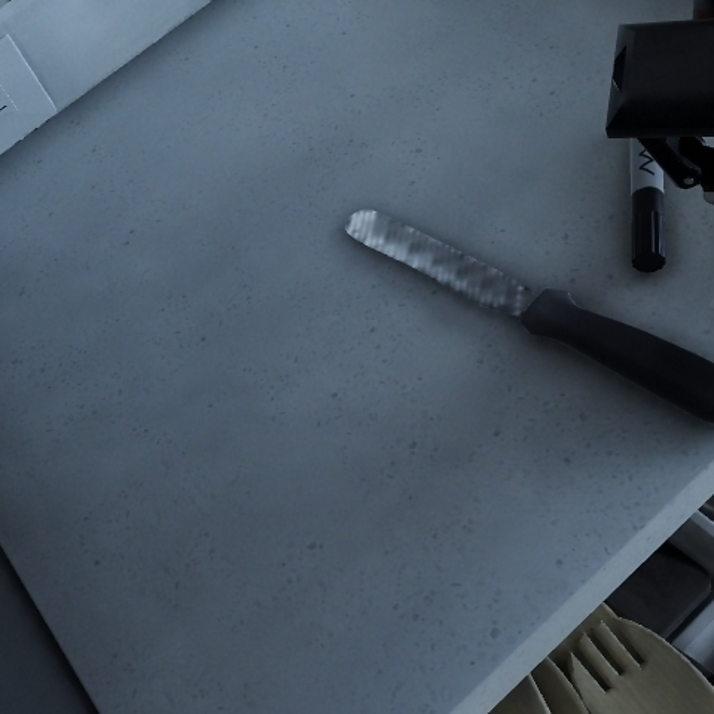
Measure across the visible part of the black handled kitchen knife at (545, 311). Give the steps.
Physical span ≈ 3.2 cm
Edge pixels: (534, 335), (557, 288)
Span in the image = √((557 - 534)² + (335 - 288)²) = 52 px
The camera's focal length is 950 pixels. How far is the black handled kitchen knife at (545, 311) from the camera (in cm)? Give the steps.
Distance from the camera = focal length × physical span / span in the image = 950 × 3.2 / 52 = 58.5 cm
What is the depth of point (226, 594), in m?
0.53
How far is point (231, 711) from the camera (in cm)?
49.3
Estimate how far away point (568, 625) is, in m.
0.49
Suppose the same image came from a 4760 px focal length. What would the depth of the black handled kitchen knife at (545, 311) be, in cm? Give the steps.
Distance from the camera = focal length × physical span / span in the image = 4760 × 3.2 / 52 = 292.9 cm
